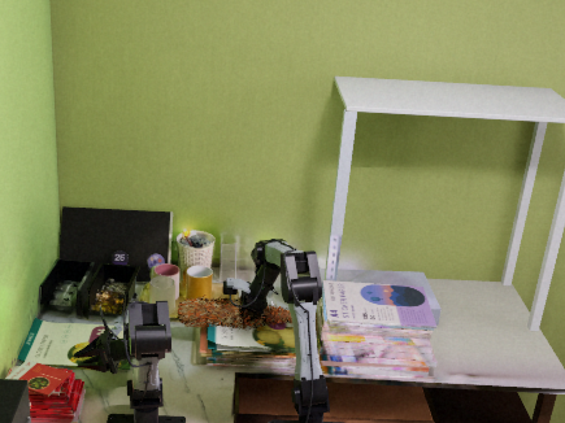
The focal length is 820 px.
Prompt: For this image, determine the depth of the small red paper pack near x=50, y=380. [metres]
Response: 2.06 metres

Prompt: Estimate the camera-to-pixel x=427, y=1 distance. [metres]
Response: 2.55 metres

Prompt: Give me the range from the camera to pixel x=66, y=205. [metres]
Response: 2.77 metres

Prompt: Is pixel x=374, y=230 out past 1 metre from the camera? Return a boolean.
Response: true

